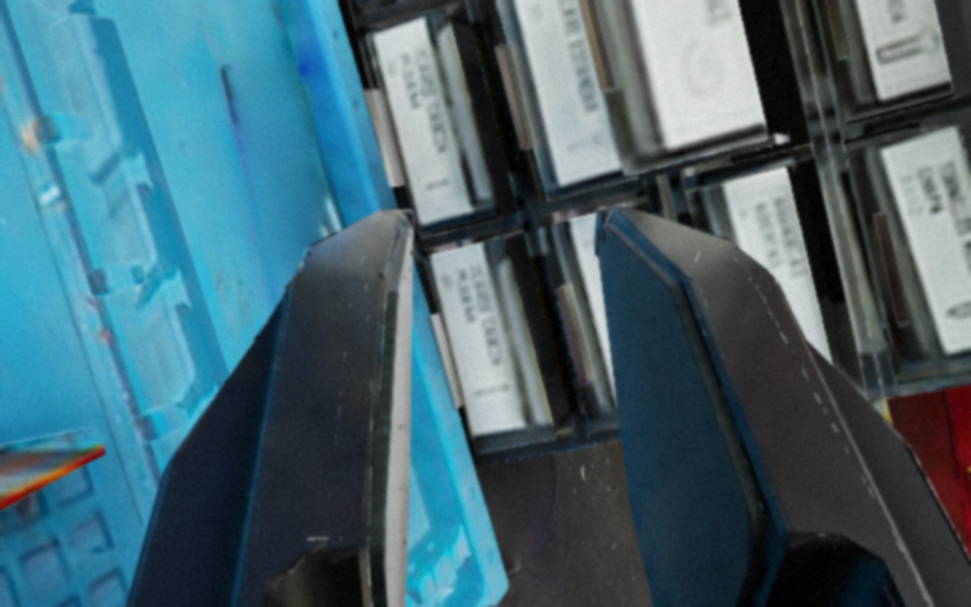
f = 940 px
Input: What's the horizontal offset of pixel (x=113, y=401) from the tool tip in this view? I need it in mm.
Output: Should be 54 millimeters to the left.
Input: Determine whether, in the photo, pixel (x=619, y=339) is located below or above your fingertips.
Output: In the photo, pixel (x=619, y=339) is below the fingertips.
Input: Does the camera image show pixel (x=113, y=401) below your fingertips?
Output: Yep.
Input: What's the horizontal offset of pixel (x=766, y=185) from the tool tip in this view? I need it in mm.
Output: Should be 59 millimeters to the right.
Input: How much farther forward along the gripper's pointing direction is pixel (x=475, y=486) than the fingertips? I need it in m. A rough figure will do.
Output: About 0.06 meters.
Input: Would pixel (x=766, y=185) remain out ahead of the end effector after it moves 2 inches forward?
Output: yep
